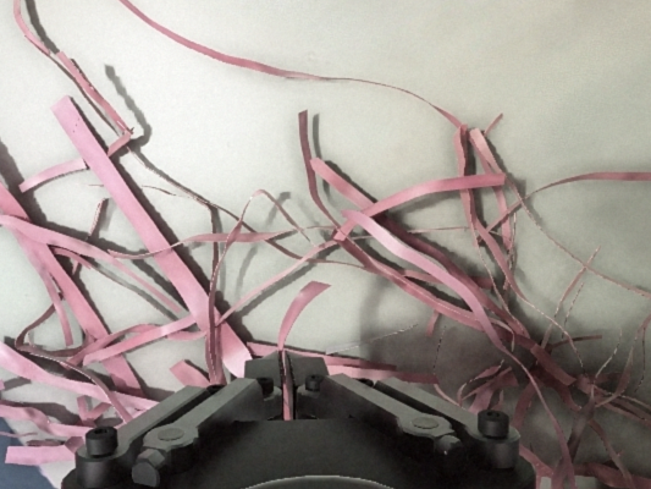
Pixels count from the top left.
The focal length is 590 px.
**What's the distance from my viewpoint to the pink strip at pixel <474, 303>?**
It's roughly 24.6 cm from the lens.

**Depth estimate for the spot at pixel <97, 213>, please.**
Around 29.8 cm.

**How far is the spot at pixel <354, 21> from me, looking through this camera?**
Approximately 27.8 cm.

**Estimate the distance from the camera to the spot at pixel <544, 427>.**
Close to 31.0 cm.

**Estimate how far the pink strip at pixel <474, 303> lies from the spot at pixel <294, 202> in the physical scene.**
I get 10.1 cm.

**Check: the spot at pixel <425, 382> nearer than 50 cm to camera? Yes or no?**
Yes

